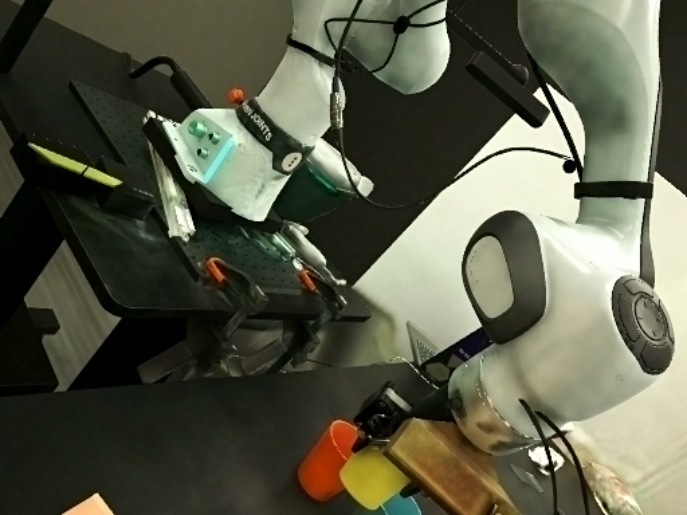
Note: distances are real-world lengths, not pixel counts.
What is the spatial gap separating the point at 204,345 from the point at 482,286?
444 mm

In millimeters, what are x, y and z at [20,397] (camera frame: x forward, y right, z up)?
(595, -317, -138)

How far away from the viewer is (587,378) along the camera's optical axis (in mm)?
426

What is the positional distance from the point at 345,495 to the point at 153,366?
12.65 inches

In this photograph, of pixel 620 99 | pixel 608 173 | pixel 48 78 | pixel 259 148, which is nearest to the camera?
pixel 620 99

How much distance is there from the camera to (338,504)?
0.812 m

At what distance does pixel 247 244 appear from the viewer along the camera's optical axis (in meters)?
0.962

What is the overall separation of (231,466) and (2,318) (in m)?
0.866

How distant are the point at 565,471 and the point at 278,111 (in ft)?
4.020

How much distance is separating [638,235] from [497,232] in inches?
5.76

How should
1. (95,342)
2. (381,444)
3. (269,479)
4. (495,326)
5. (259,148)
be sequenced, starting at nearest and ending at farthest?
(495,326) < (381,444) < (269,479) < (259,148) < (95,342)

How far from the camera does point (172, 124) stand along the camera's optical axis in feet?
3.204

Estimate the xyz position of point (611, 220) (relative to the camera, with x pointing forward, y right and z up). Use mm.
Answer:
(547, 241, 33)

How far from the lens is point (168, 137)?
926 mm

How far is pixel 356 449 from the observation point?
2.142 feet

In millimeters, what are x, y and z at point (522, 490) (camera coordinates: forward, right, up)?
(1275, 376, -489)

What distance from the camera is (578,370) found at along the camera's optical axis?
427 mm

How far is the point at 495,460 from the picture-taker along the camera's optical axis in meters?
1.295

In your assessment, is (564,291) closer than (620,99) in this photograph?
Yes

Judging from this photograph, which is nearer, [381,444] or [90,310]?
[381,444]

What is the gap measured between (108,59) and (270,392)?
76.1 centimetres

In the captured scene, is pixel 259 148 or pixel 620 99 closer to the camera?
pixel 620 99

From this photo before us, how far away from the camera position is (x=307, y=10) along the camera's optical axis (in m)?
0.813
